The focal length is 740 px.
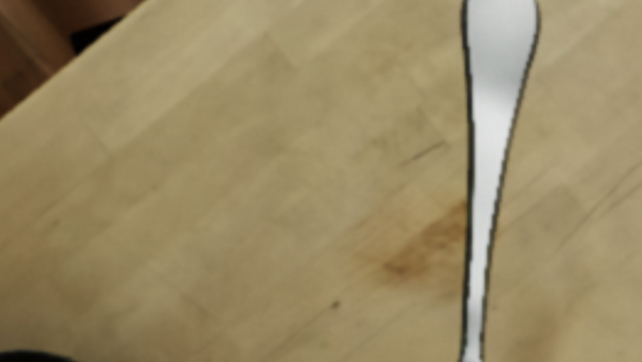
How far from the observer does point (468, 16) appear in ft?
0.614

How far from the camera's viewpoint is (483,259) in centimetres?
15.5

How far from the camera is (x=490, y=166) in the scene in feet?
0.545

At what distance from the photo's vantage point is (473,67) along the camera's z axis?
17.9 centimetres

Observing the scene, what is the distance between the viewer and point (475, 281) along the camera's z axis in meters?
0.152
